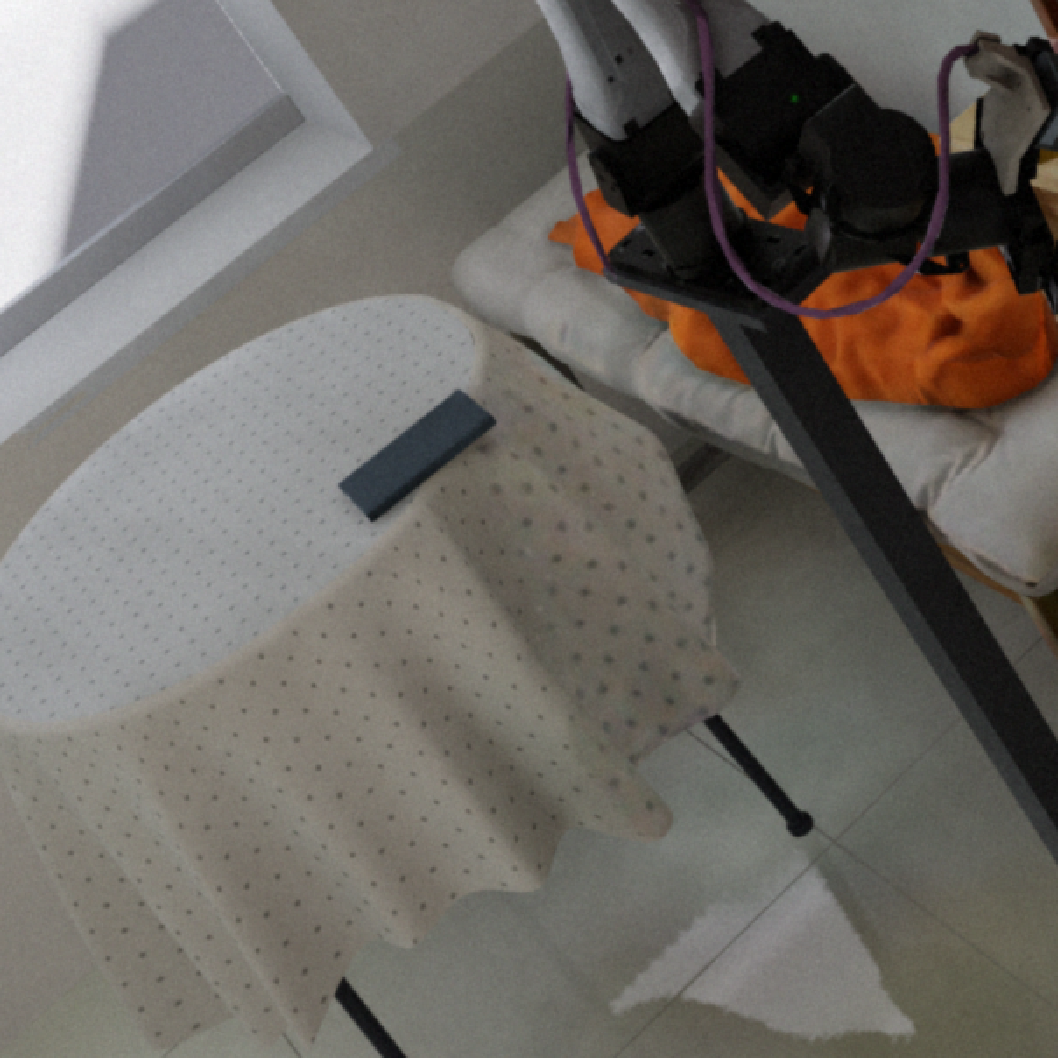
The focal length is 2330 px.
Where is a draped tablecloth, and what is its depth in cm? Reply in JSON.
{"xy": [214, 698], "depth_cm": 210.9}
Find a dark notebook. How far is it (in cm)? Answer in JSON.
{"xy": [452, 428], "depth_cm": 221.9}
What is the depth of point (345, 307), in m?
2.587
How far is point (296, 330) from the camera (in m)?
2.602
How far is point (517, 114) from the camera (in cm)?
322.5
